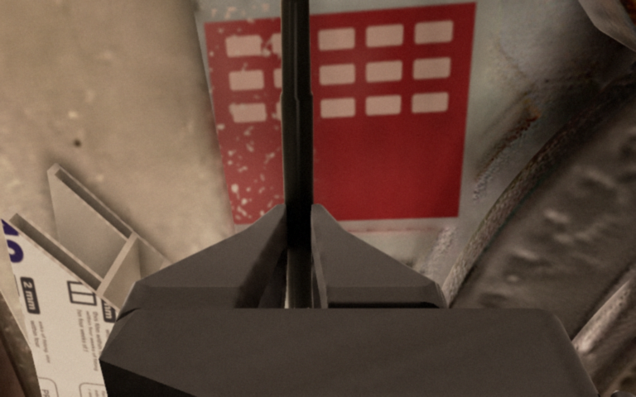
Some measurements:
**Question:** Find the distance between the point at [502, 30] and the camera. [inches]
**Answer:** The camera sees the point at [502, 30] at a depth of 7.2 inches.

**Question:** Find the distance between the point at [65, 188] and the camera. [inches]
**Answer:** The camera sees the point at [65, 188] at a depth of 8.6 inches.

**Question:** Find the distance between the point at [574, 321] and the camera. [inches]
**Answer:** The camera sees the point at [574, 321] at a depth of 6.5 inches.

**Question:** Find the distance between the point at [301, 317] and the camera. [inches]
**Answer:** The camera sees the point at [301, 317] at a depth of 3.3 inches.

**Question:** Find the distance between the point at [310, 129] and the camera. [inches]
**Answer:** The camera sees the point at [310, 129] at a depth of 5.8 inches.

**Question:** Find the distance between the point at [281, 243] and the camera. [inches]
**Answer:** The camera sees the point at [281, 243] at a depth of 5.6 inches.

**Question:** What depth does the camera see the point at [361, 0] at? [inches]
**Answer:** In camera coordinates, the point at [361, 0] has a depth of 7.1 inches.

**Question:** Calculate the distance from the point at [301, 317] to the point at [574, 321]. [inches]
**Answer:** Measured in 3D, the distance from the point at [301, 317] to the point at [574, 321] is 4.5 inches.

